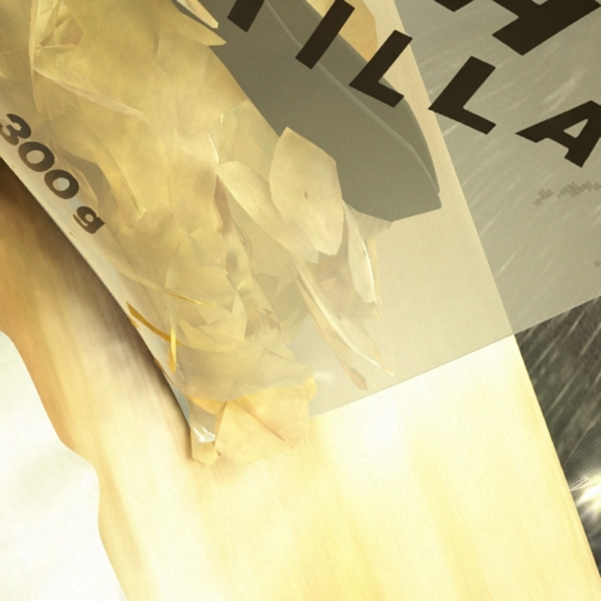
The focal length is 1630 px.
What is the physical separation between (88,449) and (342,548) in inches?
4.60

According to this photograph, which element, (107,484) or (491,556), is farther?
(491,556)

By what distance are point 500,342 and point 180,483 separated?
0.804ft

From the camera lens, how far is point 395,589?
52.2 centimetres

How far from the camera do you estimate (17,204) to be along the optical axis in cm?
42.2

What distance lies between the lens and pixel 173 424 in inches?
17.66

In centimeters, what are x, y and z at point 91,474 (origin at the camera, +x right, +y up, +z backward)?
(-5.0, -4.2, -39.0)

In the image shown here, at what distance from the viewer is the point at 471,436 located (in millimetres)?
606

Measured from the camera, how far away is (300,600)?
473 millimetres

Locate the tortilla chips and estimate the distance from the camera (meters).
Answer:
(268, 435), 0.451 meters

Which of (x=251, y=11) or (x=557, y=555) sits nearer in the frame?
(x=251, y=11)

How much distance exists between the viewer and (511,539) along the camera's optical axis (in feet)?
1.986

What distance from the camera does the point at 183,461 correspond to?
447 millimetres

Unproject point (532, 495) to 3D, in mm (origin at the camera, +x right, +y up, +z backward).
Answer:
(90, -76, -635)

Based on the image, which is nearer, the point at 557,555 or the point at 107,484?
the point at 107,484

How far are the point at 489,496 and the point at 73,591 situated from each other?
0.254 m

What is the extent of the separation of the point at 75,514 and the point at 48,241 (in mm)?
80

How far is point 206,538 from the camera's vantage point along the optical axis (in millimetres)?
444
